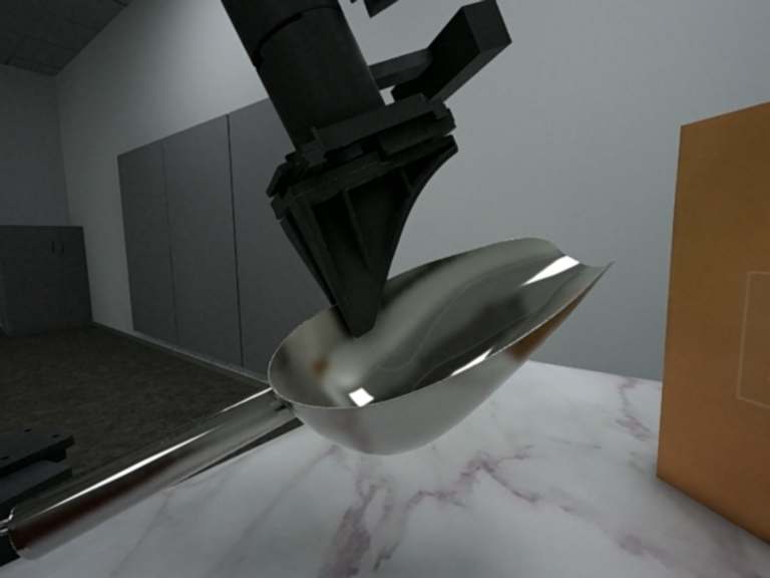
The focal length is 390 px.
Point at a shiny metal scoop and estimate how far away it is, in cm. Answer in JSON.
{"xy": [353, 402], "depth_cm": 20.6}
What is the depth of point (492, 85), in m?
1.372
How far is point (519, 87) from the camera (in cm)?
131.7
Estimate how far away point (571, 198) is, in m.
1.254
